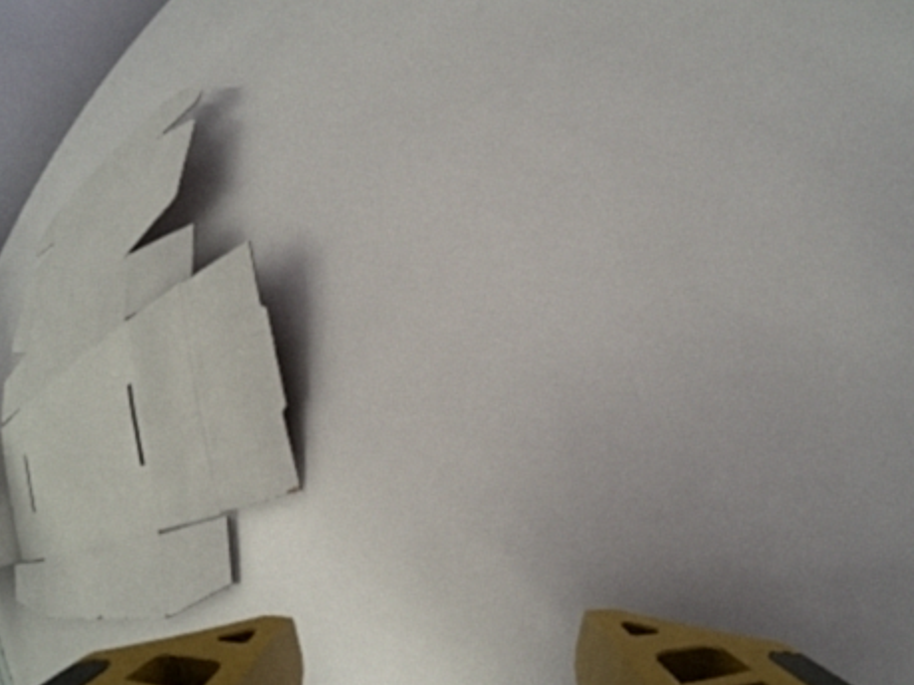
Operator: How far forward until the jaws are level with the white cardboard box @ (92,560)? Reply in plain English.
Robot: About 11.7 centimeters along the axis.
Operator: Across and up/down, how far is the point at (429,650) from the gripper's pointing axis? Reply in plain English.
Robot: The alignment correction needed for the point at (429,650) in the tool frame is 0.2 centimeters left and 4.5 centimeters down.
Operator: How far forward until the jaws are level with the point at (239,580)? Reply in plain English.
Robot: About 7.7 centimeters along the axis.
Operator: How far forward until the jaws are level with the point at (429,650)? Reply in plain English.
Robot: About 3.9 centimeters along the axis.
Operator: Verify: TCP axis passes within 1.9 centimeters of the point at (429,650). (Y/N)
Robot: N
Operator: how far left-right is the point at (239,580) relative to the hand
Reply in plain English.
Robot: Should be 7.3 centimeters left.
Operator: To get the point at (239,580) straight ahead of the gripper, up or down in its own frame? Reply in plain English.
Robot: For pointing at the point at (239,580), the required vertical shift in the gripper frame is down.
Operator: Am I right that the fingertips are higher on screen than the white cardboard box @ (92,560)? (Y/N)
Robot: N.
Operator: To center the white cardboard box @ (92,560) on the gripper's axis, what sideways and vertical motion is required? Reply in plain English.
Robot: The in-plane displacement from the gripper axis to the white cardboard box @ (92,560) amounts to 18.1 centimeters left and 8.6 centimeters down.
